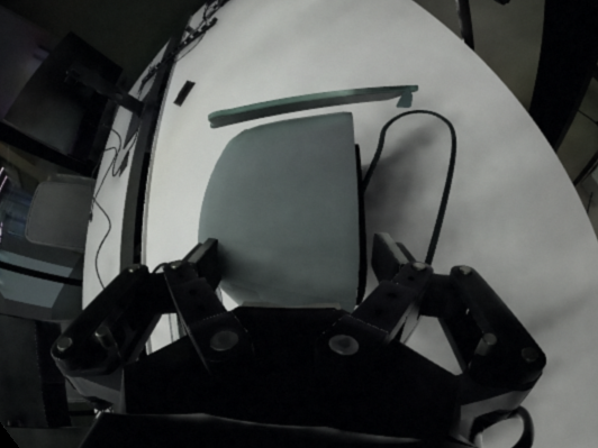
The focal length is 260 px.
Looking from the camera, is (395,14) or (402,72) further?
(395,14)

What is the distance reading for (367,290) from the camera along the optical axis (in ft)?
0.767

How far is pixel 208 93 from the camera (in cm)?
52.2

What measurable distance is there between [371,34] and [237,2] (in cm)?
69.2

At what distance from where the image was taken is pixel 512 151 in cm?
17.6

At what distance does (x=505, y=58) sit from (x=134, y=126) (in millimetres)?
1652

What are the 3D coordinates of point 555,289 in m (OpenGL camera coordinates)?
(0.207, -0.059, -0.135)

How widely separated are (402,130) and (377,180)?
0.061 m

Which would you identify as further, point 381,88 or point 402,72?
point 402,72

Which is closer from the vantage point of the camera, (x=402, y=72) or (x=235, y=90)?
(x=402, y=72)

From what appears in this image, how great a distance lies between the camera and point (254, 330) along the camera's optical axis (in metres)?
0.067

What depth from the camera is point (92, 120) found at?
68.1cm

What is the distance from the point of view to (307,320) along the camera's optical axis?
7.2 centimetres

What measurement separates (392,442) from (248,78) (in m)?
0.527

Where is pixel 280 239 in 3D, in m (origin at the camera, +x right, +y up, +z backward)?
(-0.009, -0.008, -0.127)

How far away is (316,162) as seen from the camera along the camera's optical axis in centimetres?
15.2

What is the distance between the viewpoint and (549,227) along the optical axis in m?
0.148
